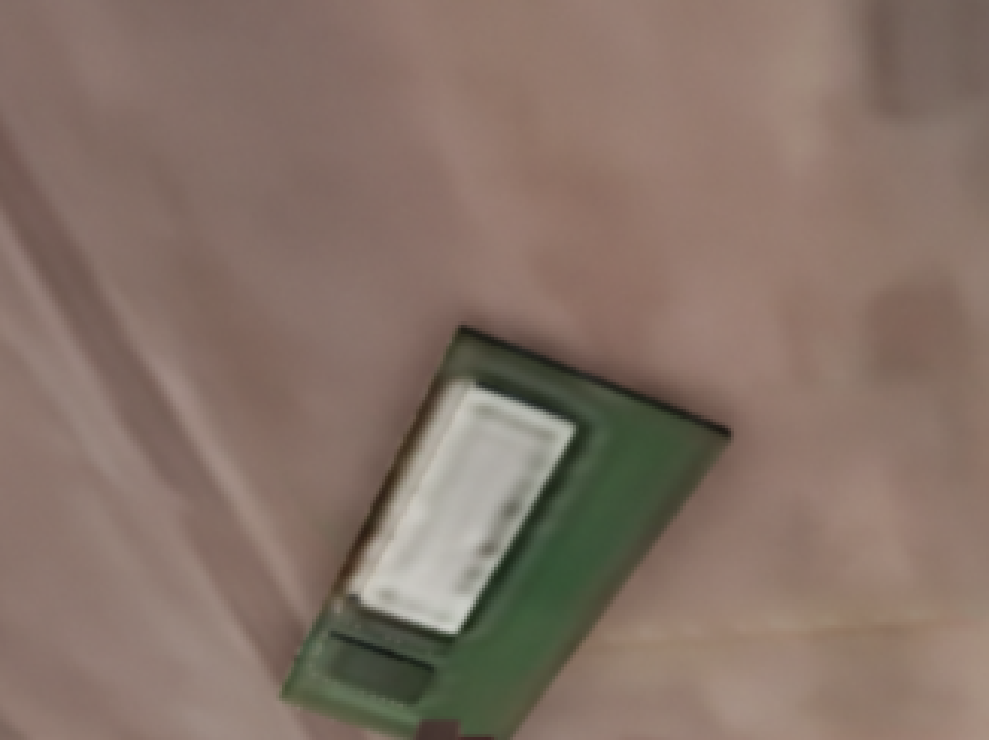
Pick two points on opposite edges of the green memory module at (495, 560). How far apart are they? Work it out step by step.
Physical size ≈ 3.0 cm
Endpoints: (373, 501), (603, 612)
Size in the image = √((603 − 373)² + (612 − 501)²) = 255 px
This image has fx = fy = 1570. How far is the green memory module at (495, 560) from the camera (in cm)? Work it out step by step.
Depth = focal length × physical size ÷ size in the image = 1570 × 3.0 ÷ 255 = 18.5 cm
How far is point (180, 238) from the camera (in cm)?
15.1
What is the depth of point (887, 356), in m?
0.152
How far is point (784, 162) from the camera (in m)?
0.137
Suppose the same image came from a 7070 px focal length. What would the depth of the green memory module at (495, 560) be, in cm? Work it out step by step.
Depth = focal length × physical size ÷ size in the image = 7070 × 3.0 ÷ 255 = 83.2 cm
